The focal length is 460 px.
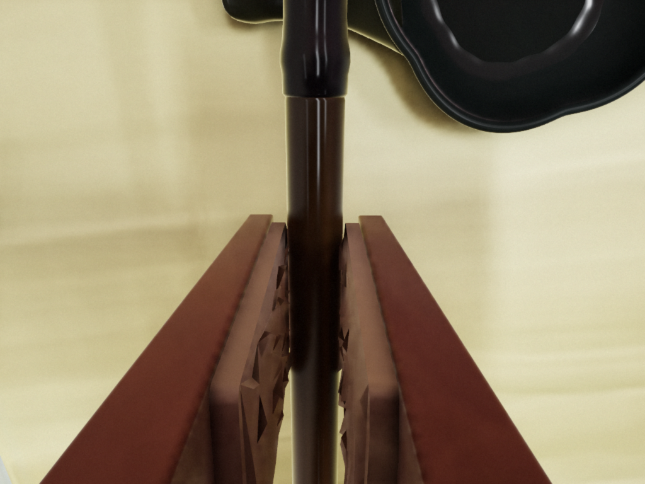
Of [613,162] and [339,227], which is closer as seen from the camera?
[339,227]

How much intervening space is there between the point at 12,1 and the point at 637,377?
0.707 feet

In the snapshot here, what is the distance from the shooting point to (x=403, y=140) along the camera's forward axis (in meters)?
0.13

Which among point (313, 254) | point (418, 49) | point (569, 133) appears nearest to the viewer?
point (313, 254)

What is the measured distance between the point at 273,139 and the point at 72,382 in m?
0.11

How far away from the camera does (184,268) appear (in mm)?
140

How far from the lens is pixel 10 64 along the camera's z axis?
12.3 centimetres

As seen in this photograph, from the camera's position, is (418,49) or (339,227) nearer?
(339,227)

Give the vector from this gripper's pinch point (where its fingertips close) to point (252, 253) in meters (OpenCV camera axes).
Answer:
(-0.007, -0.006, -0.018)

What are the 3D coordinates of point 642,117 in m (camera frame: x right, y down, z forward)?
(0.089, -0.034, 0.126)

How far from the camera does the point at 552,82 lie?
0.11 metres

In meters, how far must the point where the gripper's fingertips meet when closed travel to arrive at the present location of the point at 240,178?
0.07

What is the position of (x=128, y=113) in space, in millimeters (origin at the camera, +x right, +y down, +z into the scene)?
(-54, -36, 127)

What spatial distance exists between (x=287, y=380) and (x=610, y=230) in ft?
0.39

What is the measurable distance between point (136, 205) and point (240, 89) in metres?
0.05

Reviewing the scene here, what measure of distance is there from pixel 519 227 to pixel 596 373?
0.192 feet

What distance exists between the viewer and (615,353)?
14.8cm

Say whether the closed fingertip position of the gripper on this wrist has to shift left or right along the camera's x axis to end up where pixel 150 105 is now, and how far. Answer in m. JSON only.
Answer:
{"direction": "left", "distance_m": 0.047}

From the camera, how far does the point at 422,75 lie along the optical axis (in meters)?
0.10

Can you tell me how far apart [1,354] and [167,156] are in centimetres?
8.8

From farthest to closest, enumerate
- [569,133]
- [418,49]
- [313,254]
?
[569,133] → [418,49] → [313,254]

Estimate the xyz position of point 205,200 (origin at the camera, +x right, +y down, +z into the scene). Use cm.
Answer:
(-3.4, -1.2, 13.4)

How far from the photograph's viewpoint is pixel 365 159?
5.11 inches

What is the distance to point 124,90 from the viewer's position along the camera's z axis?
0.12 m

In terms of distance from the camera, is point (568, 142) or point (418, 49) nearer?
point (418, 49)

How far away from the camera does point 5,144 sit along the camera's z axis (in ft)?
0.42

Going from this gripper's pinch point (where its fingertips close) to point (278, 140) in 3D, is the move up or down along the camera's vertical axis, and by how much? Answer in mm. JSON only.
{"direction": "up", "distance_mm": 36}
